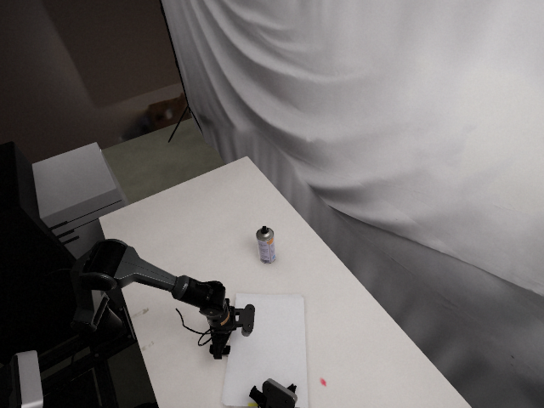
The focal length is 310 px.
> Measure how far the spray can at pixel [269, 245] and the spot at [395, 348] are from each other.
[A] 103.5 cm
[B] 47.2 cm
[B]
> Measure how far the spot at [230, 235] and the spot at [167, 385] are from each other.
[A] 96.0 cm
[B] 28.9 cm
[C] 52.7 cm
[C]
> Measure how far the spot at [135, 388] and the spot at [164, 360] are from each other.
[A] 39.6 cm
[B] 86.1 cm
[B]
